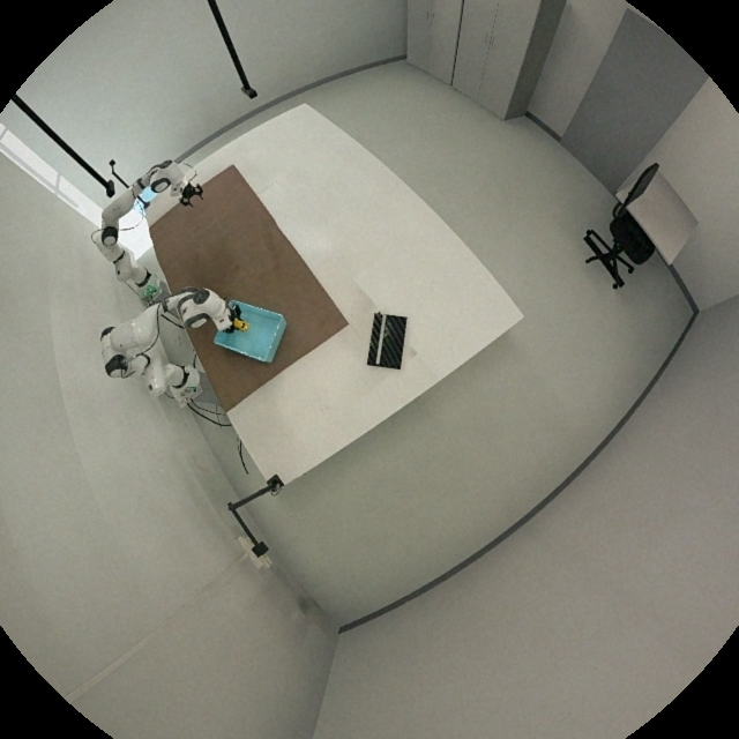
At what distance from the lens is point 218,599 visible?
3.929 ft

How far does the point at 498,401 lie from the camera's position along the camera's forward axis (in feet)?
7.02

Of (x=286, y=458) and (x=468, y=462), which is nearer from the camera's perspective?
(x=286, y=458)

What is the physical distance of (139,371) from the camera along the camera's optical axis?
1.14m

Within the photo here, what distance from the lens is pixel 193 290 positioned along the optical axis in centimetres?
109.2

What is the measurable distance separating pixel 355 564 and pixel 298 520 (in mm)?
543

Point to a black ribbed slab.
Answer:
[394,328]

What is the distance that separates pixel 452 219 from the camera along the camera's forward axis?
239.5 cm

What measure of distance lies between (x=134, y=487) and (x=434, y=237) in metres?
2.11

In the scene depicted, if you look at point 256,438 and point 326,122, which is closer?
point 256,438

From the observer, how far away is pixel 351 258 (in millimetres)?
1567

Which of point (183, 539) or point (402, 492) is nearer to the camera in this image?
point (183, 539)

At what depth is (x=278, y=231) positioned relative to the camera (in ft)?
5.33

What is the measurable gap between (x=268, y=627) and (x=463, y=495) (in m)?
1.60

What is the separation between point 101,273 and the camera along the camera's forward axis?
1814mm

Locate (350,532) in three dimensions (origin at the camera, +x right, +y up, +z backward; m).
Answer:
(-0.139, -1.195, -2.048)

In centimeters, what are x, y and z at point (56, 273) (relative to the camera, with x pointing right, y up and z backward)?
(-210.7, 64.8, -123.7)

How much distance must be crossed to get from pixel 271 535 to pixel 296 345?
5.091 feet
